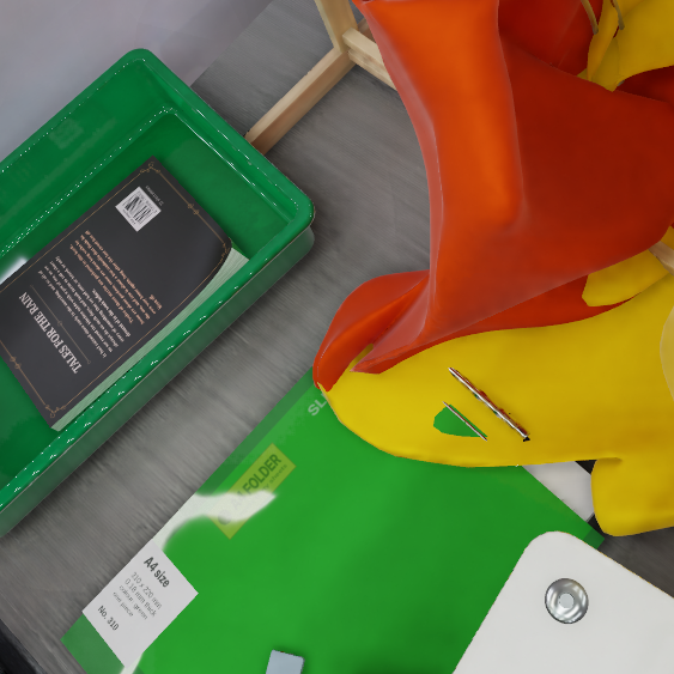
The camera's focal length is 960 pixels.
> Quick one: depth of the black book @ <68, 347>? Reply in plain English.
About 81.3 cm from the camera.
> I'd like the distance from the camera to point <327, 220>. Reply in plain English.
About 81.2 cm from the camera.
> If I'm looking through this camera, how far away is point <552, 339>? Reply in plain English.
I'd say 71.1 cm.
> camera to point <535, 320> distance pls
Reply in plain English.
About 69.9 cm from the camera.
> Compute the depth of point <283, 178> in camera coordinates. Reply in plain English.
Depth: 75.1 cm.
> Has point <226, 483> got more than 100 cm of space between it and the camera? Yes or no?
No.
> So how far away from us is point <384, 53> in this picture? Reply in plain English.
The camera is 43.4 cm from point <384, 53>.
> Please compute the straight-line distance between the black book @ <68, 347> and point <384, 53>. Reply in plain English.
About 47.3 cm, straight-line.
